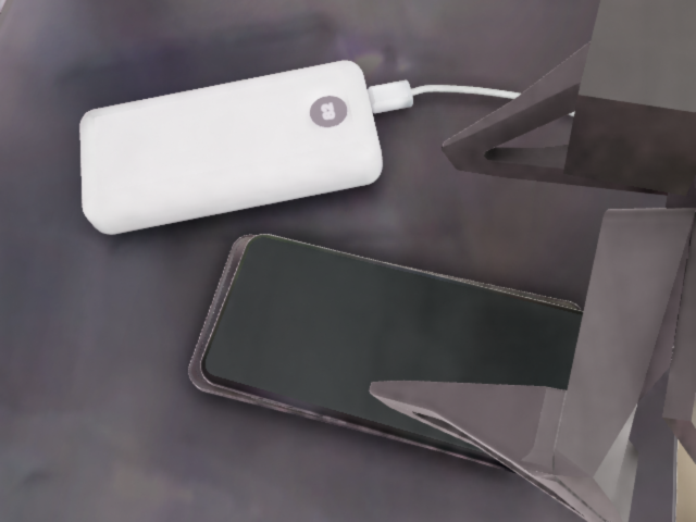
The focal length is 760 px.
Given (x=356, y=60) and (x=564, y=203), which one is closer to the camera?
(x=564, y=203)

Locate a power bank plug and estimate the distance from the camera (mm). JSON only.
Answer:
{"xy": [393, 92], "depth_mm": 391}

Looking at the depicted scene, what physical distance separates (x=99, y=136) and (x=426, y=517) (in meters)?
0.241

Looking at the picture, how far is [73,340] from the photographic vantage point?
369mm

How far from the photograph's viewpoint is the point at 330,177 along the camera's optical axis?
14.59 inches

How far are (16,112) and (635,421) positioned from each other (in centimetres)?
36.4

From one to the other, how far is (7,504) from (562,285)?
10.78 inches

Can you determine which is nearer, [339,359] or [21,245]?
[339,359]

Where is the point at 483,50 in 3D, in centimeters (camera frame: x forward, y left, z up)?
(42.2, -7.5, 11.7)

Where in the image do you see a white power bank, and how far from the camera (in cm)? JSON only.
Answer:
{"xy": [163, 165], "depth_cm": 37.0}

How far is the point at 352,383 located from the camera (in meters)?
0.326

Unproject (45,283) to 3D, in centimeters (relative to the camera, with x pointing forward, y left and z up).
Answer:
(38.3, 15.4, -1.1)

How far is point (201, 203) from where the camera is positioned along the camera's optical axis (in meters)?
0.371

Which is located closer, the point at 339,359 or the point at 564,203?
the point at 339,359

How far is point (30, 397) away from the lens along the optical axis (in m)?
0.359

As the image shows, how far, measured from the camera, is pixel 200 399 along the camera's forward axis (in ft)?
1.154

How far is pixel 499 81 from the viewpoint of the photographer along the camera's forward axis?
41.2 cm

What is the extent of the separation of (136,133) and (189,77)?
0.221ft

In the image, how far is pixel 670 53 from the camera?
0.123 metres
